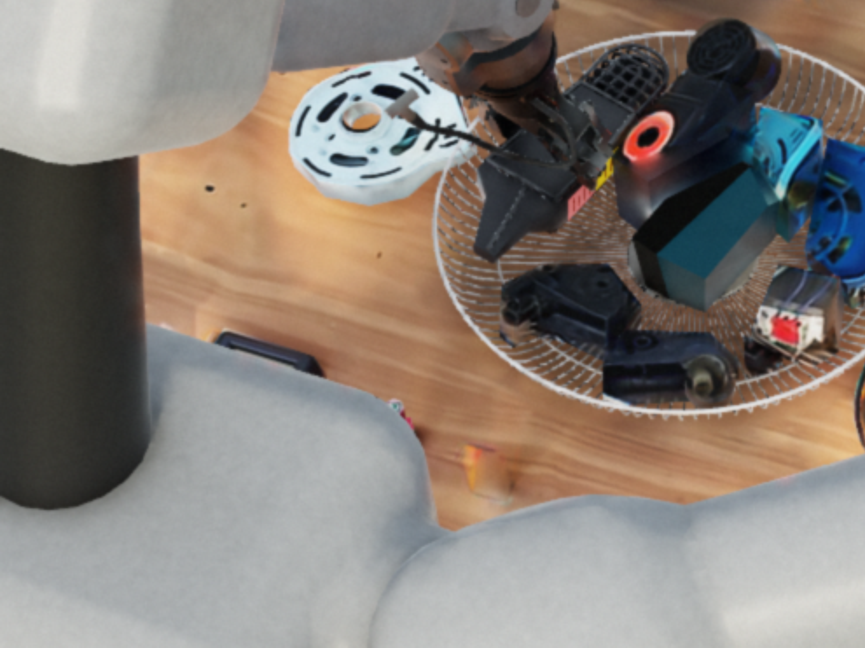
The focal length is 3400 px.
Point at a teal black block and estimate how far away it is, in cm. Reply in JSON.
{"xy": [691, 247], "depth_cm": 232.7}
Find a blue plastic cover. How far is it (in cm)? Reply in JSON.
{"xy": [850, 241], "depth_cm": 235.9}
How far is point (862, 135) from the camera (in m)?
2.457
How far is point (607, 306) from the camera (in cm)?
233.7
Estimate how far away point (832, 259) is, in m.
2.354
